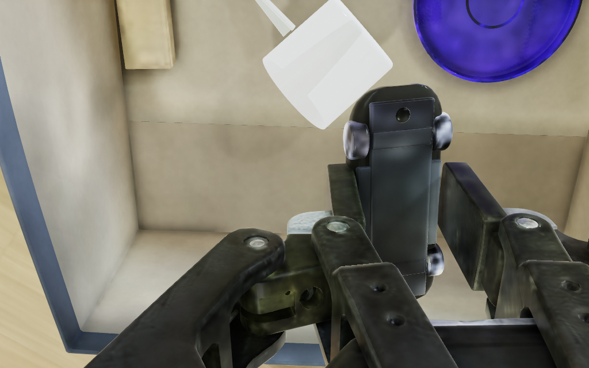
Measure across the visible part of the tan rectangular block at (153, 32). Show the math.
Real size ≈ 2.7 cm
Edge pixels: (120, 36), (173, 31)
Size in pixels = √((173 - 120)² + (36 - 31)²) = 53 px
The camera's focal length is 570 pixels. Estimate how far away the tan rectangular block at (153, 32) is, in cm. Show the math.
Distance = focal length · real size / size in pixels = 570 · 2.7 / 53 = 29.0 cm
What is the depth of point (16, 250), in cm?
118.7
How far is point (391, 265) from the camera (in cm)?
10.5
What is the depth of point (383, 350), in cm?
8.5
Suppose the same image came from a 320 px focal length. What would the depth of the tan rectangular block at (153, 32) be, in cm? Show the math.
Distance = focal length · real size / size in pixels = 320 · 2.7 / 53 = 16.3 cm
